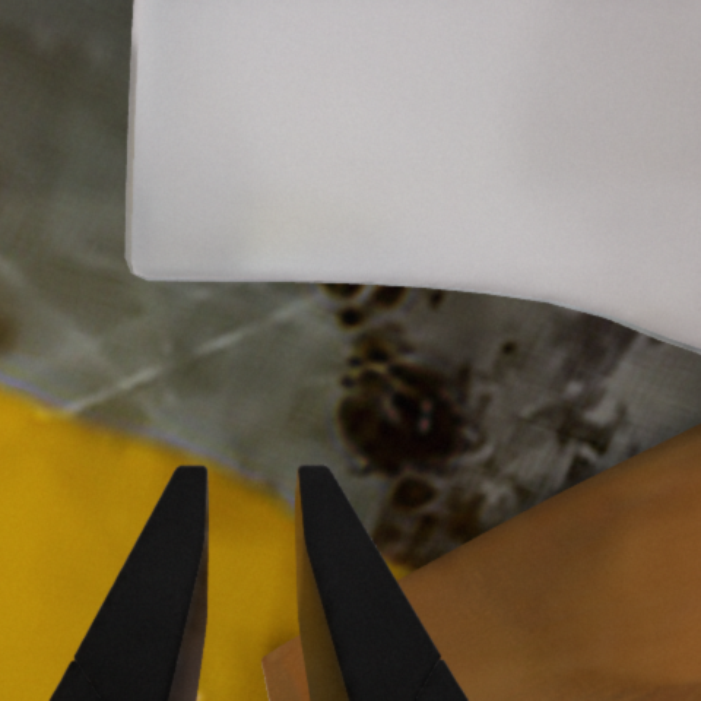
Query: Does the point at (468, 143) lie left or right of the jaws?
Result: Right
Query: Operator check: the point at (634, 668) left or right of TCP?
Result: Right
Query: What lateral offset do the fingertips have to make up to be aligned with the point at (411, 225), in centimetres?
Result: Right 2.1 cm
Query: Along the gripper's pointing direction, would the point at (634, 668) lie beyond a 5 cm advance? Write 1 for yes and 0 for no.
Result: 0
Query: Along the approach axis, how far is the point at (468, 143) ahead of the jaws, in centimetres?
Result: Approx. 2.8 cm
Query: Still short of the point at (411, 225) after the jaws advance 1 cm straight ahead? Write 1 for yes and 0 for no.
Result: 1
